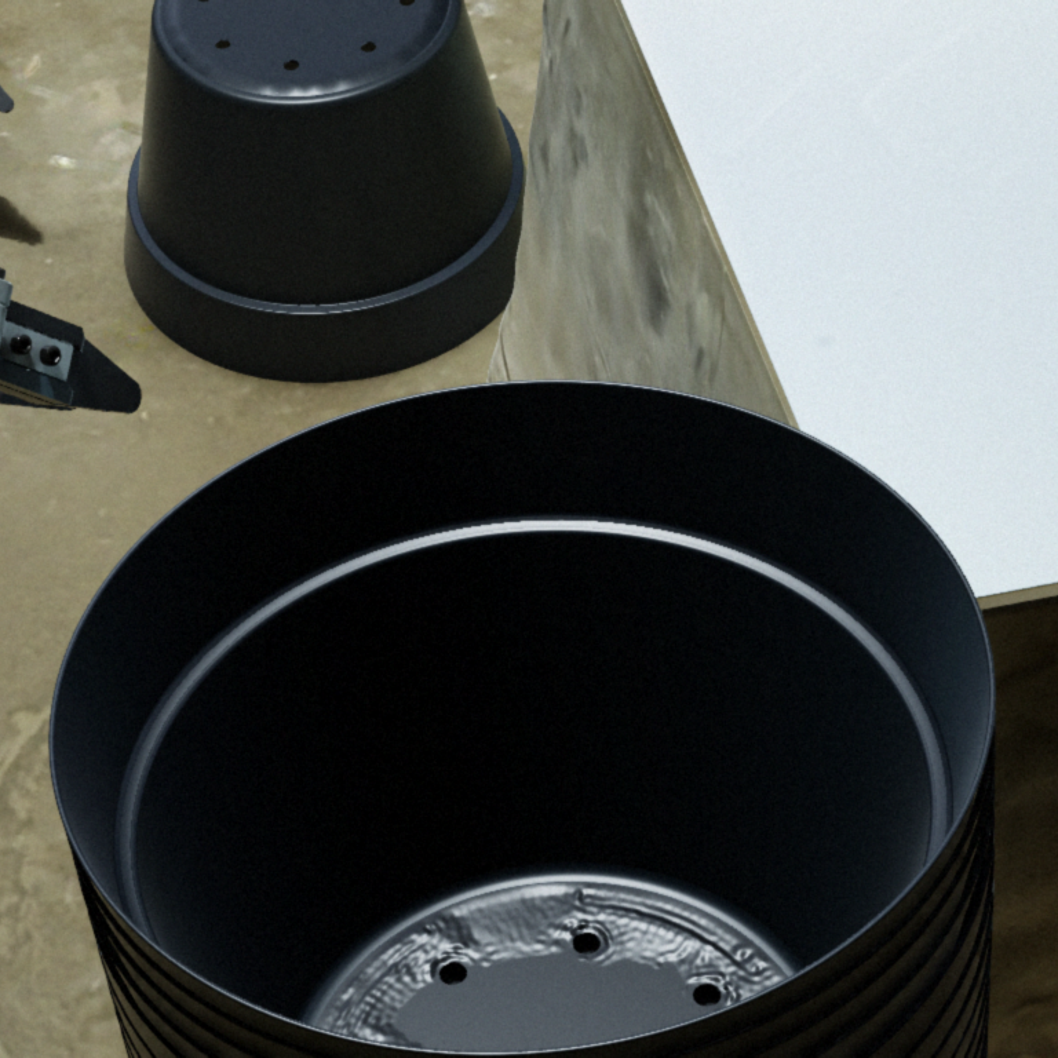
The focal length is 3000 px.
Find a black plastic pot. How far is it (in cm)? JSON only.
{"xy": [601, 752], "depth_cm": 84.4}
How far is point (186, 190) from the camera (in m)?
1.496
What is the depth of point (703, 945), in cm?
84.3
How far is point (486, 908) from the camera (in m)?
0.861
